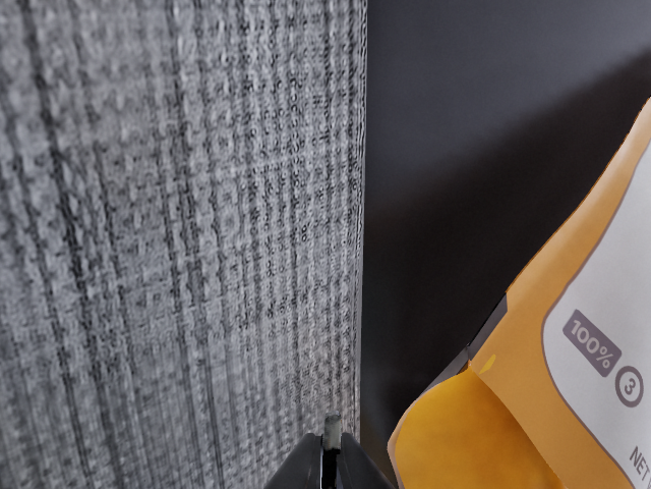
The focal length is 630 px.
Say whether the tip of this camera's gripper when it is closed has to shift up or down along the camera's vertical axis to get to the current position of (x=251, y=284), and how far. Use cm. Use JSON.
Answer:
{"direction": "up", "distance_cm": 2.9}

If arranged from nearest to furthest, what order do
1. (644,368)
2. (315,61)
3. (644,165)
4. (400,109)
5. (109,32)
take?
(109,32) → (315,61) → (400,109) → (644,368) → (644,165)

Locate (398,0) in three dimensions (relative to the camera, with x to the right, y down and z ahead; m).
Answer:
(0.013, -0.045, 0.117)

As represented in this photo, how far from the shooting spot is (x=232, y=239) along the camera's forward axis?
4.04 inches

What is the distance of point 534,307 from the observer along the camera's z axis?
0.452 feet

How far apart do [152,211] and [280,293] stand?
1.22 inches

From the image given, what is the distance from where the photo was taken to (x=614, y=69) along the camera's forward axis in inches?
7.38

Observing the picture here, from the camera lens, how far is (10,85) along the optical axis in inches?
2.91

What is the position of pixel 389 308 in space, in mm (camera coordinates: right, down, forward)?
(14, 14, 142)

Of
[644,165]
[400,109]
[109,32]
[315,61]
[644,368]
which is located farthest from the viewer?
[644,165]

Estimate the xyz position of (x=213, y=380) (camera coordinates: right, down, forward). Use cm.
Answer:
(-1.9, 2.3, 10.9)

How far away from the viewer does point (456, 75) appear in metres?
0.135

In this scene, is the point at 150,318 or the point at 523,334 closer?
the point at 150,318

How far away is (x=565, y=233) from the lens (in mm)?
145

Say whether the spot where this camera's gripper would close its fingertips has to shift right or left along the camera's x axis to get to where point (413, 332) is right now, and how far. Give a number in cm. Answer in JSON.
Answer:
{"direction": "right", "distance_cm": 2.1}

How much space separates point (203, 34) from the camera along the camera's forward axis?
89mm

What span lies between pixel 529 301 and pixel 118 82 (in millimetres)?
96

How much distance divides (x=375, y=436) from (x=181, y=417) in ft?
0.202

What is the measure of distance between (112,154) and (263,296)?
0.125ft

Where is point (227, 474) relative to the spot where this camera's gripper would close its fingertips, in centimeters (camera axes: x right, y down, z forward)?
(-1.8, 0.7, 0.7)

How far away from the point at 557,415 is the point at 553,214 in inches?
2.89

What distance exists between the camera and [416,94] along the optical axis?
128mm

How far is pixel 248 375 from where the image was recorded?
0.114 metres

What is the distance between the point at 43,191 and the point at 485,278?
4.70 inches

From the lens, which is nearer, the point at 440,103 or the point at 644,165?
the point at 440,103

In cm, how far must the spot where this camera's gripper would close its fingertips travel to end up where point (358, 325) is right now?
3.0

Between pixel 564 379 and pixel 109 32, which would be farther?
pixel 564 379
